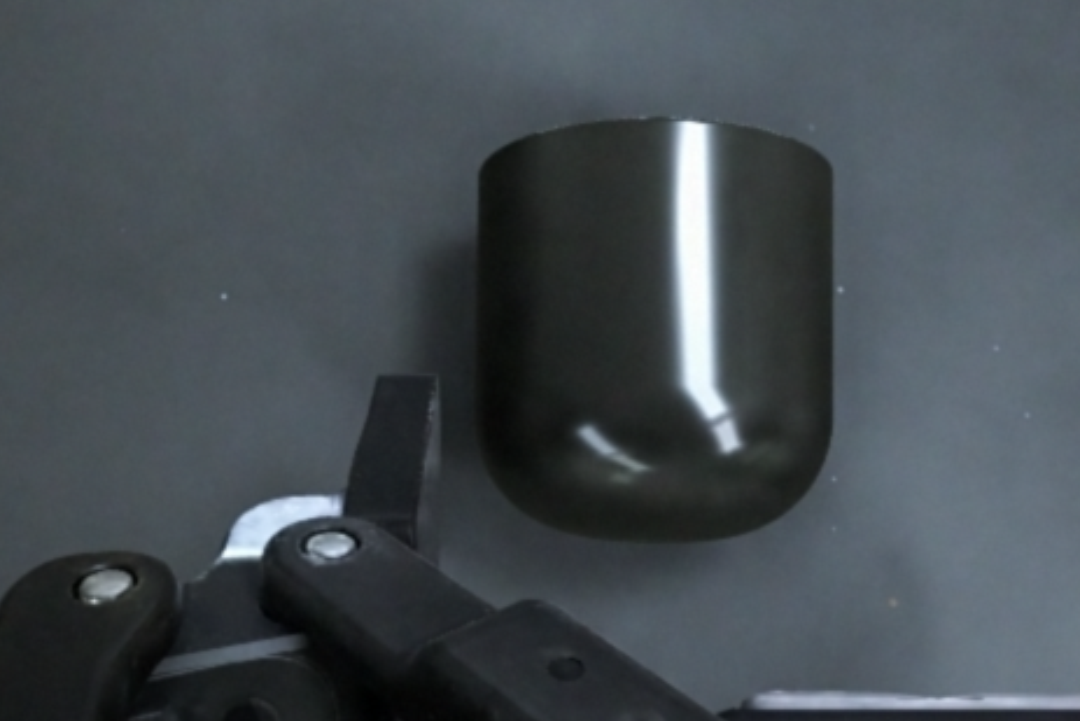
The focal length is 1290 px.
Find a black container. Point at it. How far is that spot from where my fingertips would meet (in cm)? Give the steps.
Where the fingertips would meet: at (758, 399), depth ≈ 17.3 cm
Black container: at (614, 425), depth ≈ 16.1 cm
Forward = object depth - fingertip depth = 16.1 - 17.3 = -1.2 cm
Right of the fingertips ≈ -2.0 cm
Down from the fingertips ≈ 0.3 cm
Total distance = sqrt(forward^2 + right^2 + down^2) = sqrt((-1.2)^2 + (-2.0)^2 + 0.3^2) = 2.4 cm
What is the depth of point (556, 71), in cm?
22.1
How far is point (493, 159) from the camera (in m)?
0.180
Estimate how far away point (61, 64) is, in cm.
21.4
